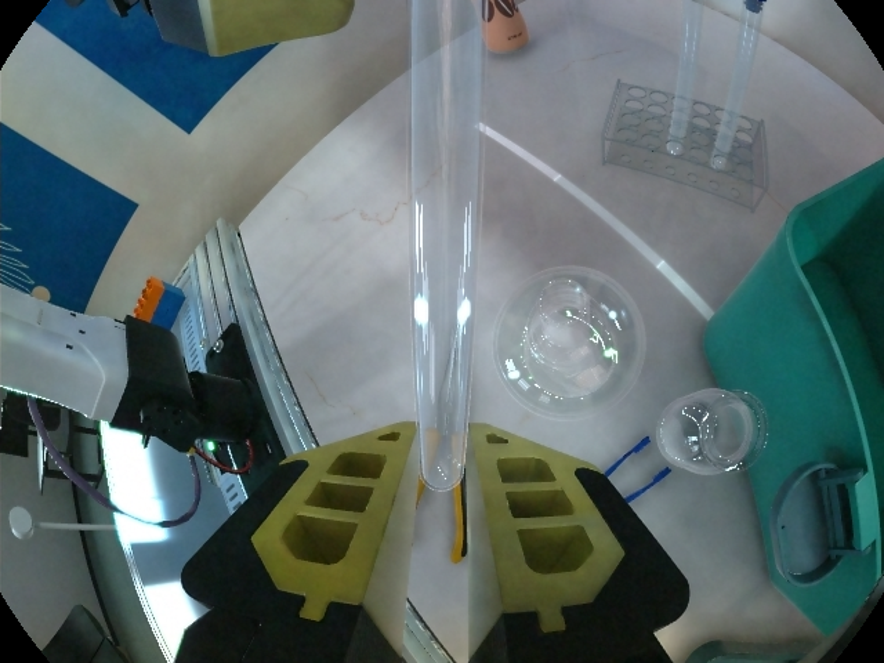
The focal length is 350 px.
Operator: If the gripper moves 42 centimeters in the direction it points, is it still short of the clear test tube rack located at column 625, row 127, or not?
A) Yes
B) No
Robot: B
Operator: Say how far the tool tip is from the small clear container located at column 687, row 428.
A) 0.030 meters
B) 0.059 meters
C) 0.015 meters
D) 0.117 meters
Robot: D
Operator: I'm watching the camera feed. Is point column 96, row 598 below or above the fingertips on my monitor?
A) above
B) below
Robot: B
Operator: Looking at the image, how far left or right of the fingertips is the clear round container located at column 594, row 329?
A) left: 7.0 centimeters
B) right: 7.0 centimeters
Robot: B
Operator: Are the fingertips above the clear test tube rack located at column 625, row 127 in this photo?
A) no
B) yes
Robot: A
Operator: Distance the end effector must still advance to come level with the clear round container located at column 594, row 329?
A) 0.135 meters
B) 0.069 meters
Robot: B
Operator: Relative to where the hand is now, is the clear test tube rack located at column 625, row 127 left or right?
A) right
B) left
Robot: A
